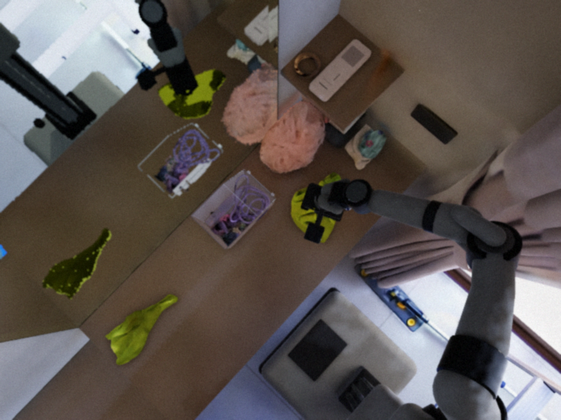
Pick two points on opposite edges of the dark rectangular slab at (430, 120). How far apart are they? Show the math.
Real span: about 11.8 cm
Edge pixels: (414, 107), (452, 139)
Span in the image = sqrt((452 - 414)^2 + (139 - 107)^2) = 50 px
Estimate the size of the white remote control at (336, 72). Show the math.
Real span: about 16.2 cm
Edge pixels: (315, 95), (364, 45)
Span in the image = sqrt((364 - 315)^2 + (95 - 45)^2) = 70 px
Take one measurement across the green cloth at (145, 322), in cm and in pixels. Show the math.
Real span: about 21.0 cm
Edge pixels: (114, 352), (175, 296)
Span in the image = sqrt((175 - 114)^2 + (352 - 296)^2) = 83 px
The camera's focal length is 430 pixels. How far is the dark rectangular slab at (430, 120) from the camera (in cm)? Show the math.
Depth = focal length * real span / span in the image = 430 * 11.8 / 50 = 101.5 cm
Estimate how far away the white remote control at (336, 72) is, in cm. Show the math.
Depth = focal length * real span / span in the image = 430 * 16.2 / 70 = 99.5 cm
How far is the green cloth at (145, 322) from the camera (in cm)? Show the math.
Depth = focal length * real span / span in the image = 430 * 21.0 / 83 = 108.8 cm
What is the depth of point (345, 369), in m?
1.747
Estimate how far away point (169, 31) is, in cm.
56.3
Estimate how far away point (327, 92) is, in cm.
95.3
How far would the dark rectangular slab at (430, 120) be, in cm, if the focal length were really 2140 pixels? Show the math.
Depth = focal length * real span / span in the image = 2140 * 11.8 / 50 = 505.0 cm
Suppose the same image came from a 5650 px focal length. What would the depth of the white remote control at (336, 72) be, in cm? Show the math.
Depth = focal length * real span / span in the image = 5650 * 16.2 / 70 = 1307.6 cm
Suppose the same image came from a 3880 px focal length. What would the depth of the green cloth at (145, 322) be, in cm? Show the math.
Depth = focal length * real span / span in the image = 3880 * 21.0 / 83 = 981.7 cm
